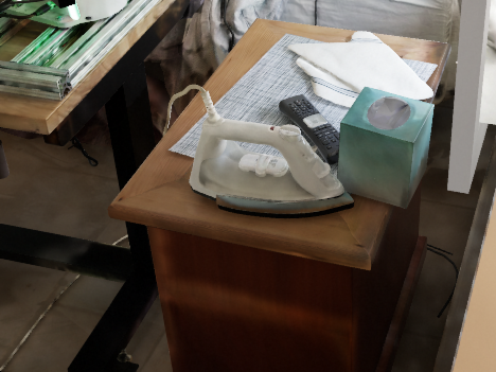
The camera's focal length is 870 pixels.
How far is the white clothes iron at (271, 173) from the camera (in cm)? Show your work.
Actual size ≈ 25.4 cm
Opposite edges: (198, 144), (353, 205)
Size in the image = sqrt((353 - 198)^2 + (205 - 144)^2) = 167 px
Depth = focal length * actual size / size in the image = 870 * 25.4 / 167 = 132.3 cm
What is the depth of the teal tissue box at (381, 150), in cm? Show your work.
Actual size ≈ 16.7 cm
Opposite edges: (369, 198), (397, 94)
Size in the image = sqrt((397 - 369)^2 + (198 - 94)^2) = 108 px
Depth = focal length * actual size / size in the image = 870 * 16.7 / 108 = 134.5 cm
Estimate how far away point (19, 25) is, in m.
1.614
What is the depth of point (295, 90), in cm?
162.0
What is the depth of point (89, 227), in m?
2.235
